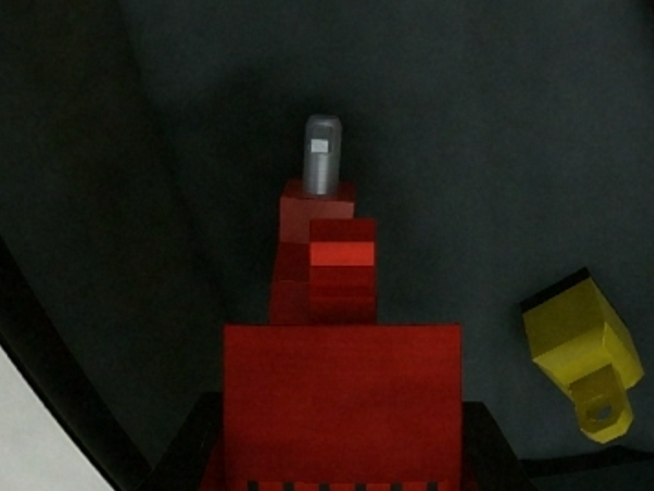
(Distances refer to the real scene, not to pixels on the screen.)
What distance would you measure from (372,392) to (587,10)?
14.9cm

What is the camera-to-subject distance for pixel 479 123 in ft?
0.654

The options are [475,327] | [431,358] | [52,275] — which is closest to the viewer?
[431,358]

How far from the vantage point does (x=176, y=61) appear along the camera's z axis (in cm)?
20.2

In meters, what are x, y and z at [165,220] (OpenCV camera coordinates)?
(-0.058, -0.008, 0.214)

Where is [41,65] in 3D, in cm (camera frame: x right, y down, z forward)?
(-7.5, -4.6, 14.1)

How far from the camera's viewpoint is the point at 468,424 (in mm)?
103

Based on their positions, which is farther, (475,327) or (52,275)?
(475,327)

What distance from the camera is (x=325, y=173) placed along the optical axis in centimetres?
19.7

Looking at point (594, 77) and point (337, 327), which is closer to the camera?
point (337, 327)

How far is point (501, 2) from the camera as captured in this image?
0.177 metres

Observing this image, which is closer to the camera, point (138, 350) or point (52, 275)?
point (52, 275)

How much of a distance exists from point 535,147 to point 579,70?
3.4 cm

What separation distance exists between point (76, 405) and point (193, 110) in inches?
4.45

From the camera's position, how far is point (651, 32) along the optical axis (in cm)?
17.7

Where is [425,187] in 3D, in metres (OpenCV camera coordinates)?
(0.036, -0.021, 0.216)

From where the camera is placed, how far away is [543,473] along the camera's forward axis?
0.995 feet

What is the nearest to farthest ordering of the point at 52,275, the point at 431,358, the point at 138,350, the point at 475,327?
the point at 431,358 < the point at 52,275 < the point at 138,350 < the point at 475,327

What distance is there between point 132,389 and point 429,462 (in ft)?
0.388

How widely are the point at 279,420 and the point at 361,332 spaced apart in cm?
2.0

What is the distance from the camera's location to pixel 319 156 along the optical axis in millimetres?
195

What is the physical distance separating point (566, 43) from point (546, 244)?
8.7 centimetres

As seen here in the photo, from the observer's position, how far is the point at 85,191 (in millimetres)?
162
